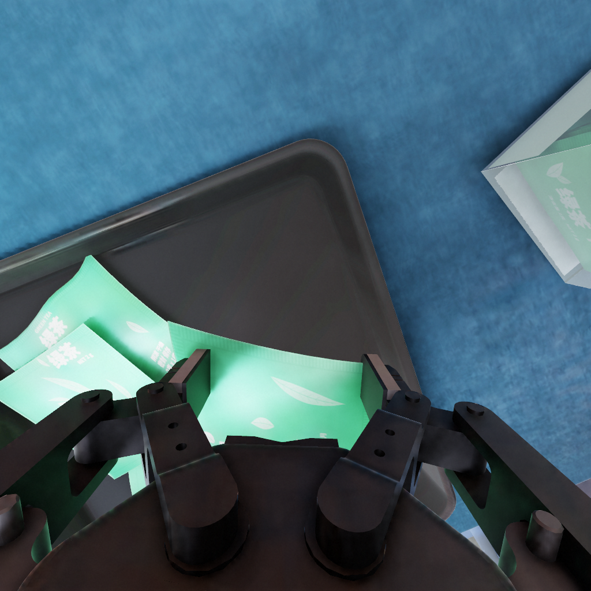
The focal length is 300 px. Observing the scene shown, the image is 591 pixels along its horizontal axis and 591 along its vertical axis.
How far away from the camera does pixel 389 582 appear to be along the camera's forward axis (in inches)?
1.93

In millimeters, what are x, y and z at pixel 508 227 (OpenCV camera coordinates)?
(143, -46, 201)

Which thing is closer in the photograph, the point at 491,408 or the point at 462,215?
the point at 462,215

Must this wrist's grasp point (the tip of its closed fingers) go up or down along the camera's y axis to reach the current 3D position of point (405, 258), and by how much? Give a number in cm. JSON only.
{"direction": "up", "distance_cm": 6.1}

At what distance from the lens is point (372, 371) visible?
127mm

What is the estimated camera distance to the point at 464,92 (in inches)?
7.12

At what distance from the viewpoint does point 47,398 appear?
0.200 metres

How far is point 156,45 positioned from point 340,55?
10.4cm

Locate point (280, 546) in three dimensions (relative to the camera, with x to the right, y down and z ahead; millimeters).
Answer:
(-3, 45, 54)

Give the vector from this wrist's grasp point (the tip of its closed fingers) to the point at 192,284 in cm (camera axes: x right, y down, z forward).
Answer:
(-6.4, -4.3, 4.9)

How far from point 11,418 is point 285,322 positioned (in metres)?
0.201

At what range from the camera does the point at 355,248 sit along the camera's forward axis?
17.9 centimetres

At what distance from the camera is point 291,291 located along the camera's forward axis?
203mm

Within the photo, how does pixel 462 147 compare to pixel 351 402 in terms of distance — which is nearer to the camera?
pixel 351 402

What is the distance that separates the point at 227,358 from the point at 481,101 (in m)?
0.211

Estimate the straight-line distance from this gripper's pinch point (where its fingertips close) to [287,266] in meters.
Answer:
0.074

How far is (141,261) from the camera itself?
194 millimetres

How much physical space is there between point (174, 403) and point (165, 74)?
0.182 meters

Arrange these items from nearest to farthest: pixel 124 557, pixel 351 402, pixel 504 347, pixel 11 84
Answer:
1. pixel 124 557
2. pixel 351 402
3. pixel 11 84
4. pixel 504 347

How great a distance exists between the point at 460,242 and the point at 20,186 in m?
0.281

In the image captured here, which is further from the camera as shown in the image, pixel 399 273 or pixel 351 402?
pixel 399 273

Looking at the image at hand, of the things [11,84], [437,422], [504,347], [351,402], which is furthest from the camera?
[504,347]

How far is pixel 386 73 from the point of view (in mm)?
177

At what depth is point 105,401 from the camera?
3.72 inches

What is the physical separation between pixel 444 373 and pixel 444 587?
0.198 metres

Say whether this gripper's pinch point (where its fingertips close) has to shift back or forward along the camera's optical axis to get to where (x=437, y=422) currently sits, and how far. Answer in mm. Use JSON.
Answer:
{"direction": "back", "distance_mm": 51}

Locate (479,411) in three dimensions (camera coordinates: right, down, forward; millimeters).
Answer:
(58, 37, 95)
